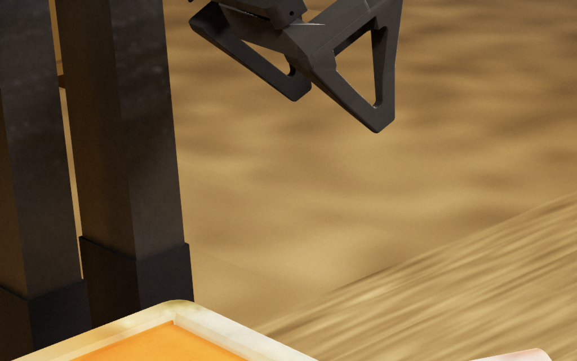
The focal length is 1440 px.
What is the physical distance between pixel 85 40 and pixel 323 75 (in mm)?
372

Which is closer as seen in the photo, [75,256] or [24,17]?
[24,17]

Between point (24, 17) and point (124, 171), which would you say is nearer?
point (24, 17)

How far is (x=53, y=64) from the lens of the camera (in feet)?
3.283

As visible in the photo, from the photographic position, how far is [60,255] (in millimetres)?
1040

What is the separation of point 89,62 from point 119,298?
0.615ft

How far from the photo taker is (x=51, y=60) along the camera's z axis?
99.9 cm

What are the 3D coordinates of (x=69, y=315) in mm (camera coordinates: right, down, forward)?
(-160, 99, 1054)

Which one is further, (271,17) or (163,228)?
(163,228)

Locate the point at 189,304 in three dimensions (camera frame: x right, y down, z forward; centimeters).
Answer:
(-4.1, 5.1, 59.0)

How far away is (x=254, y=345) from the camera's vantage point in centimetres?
55.0

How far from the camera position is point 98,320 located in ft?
3.782

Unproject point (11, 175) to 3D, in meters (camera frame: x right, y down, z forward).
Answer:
(-0.192, -0.004, 0.999)

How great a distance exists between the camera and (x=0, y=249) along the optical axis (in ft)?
3.424

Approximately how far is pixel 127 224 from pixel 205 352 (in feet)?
1.752

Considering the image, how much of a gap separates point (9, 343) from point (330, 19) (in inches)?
17.99

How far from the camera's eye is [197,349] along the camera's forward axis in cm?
55.9

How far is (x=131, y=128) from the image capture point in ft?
3.464

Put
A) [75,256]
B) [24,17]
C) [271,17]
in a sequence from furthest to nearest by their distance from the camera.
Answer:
1. [75,256]
2. [24,17]
3. [271,17]

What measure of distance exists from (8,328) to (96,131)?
0.160 metres

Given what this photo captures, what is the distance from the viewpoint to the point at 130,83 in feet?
3.433

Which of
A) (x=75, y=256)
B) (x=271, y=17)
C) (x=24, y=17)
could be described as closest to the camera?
(x=271, y=17)

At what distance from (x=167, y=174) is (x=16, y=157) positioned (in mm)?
132
